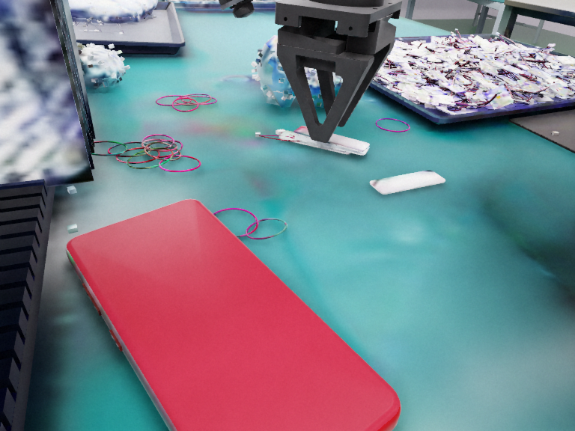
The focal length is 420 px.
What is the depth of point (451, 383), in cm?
17.9
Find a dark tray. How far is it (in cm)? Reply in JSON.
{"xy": [418, 108], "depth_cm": 42.1}
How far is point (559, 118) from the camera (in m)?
0.457
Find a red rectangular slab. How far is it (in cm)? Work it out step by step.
Pixel: (259, 349)
Edge pixels: (157, 410), (282, 282)
Span in pixels = √((282 − 157)² + (410 − 282)²) = 179 px
Physical span ≈ 7.6 cm
Distance from the camera = focal length × physical span ÷ span in pixels = 420 × 7.6 ÷ 179 = 17.8 cm
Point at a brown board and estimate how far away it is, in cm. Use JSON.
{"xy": [557, 132], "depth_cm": 41.4}
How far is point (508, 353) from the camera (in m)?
0.194
